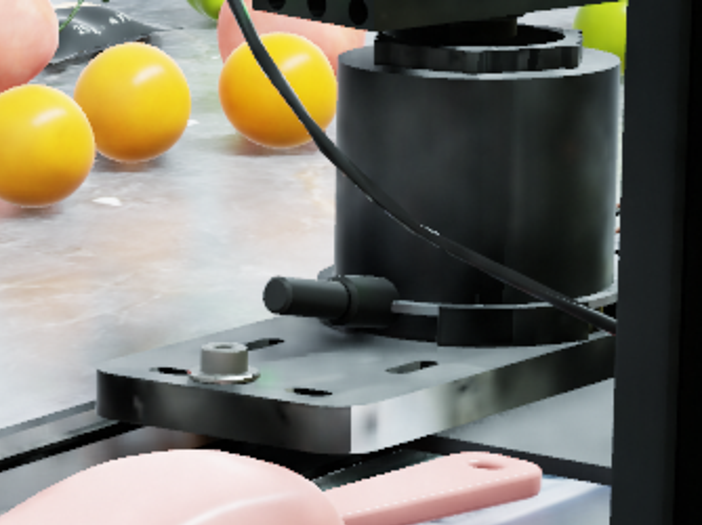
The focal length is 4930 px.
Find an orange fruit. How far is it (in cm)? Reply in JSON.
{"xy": [30, 131], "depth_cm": 128.8}
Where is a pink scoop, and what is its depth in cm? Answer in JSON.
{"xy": [146, 523], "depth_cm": 91.4}
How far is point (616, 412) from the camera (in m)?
0.711
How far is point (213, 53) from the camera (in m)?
1.544
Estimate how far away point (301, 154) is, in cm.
138.2
